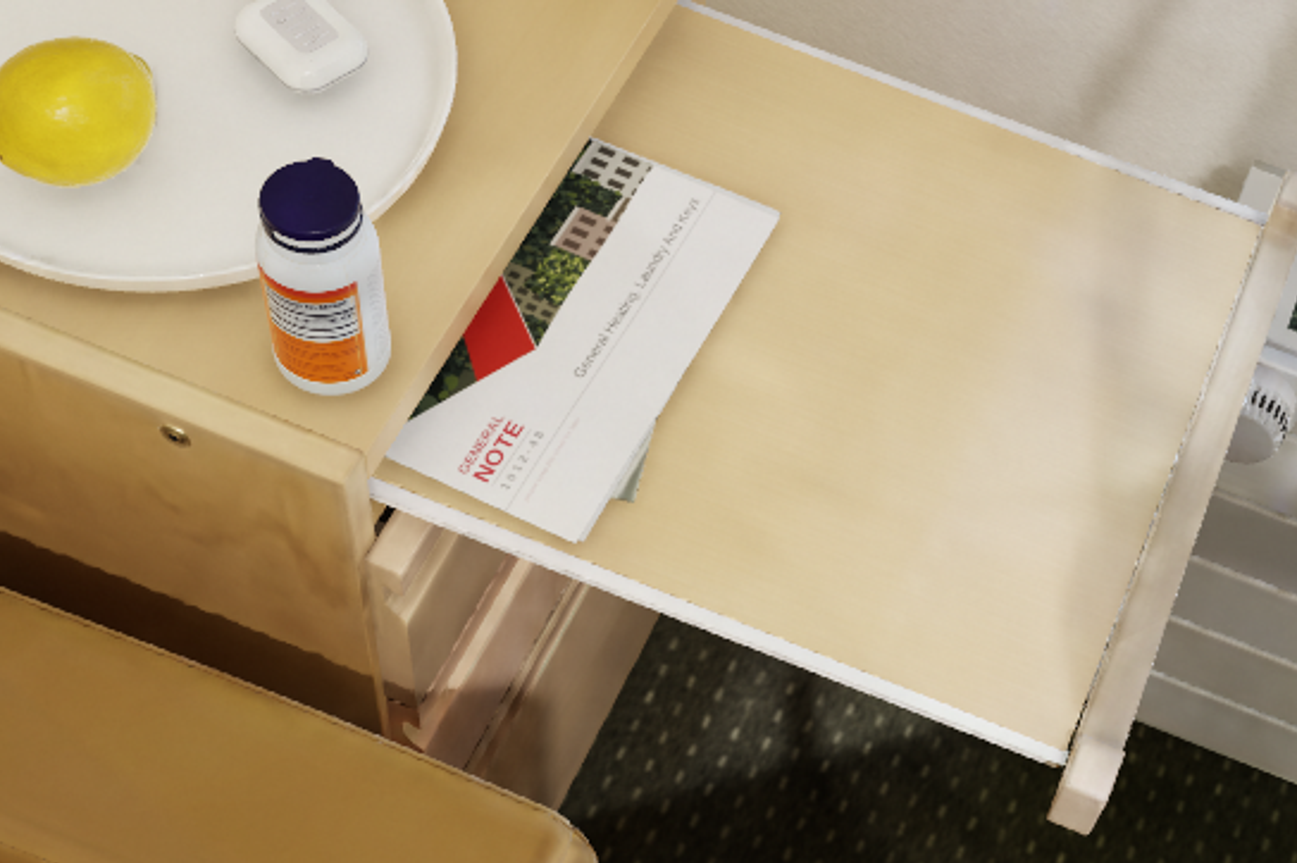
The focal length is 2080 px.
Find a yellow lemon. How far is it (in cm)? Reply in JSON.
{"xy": [89, 89], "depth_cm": 88.3}
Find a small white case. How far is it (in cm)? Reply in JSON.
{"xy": [311, 58], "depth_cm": 96.0}
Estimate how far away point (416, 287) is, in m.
0.936
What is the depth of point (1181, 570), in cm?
95.7
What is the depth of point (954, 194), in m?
1.060
